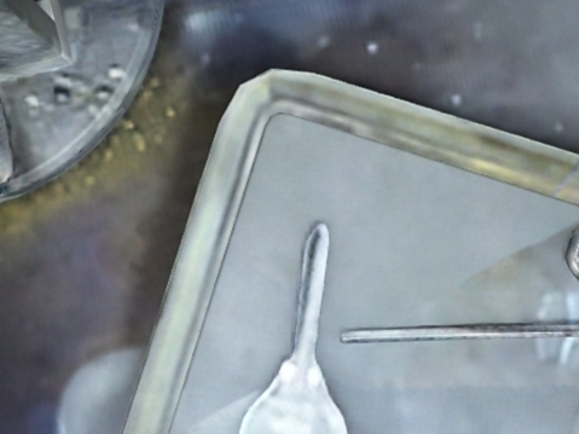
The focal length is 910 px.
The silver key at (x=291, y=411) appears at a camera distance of 17.6 cm.
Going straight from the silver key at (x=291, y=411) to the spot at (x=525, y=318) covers 5.0 cm.
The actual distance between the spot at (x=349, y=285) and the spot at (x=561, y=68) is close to 8.3 cm.
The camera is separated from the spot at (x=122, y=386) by 21.8 cm.
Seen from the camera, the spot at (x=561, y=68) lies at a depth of 22.0 cm.
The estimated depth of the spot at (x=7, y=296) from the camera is 22.2 cm.
